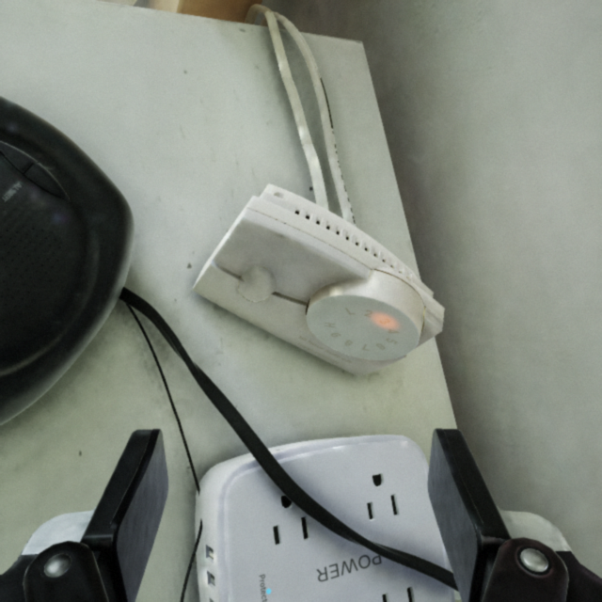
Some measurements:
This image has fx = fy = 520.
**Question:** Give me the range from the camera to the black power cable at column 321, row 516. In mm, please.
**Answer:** 210 mm

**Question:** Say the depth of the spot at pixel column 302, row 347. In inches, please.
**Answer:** 10.9 in

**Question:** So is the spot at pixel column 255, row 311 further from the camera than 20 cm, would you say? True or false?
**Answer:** true

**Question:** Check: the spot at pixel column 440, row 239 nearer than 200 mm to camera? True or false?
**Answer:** false

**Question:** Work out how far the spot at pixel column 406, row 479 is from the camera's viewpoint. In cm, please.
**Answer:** 24.0 cm

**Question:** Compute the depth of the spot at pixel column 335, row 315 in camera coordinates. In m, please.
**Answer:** 0.234 m

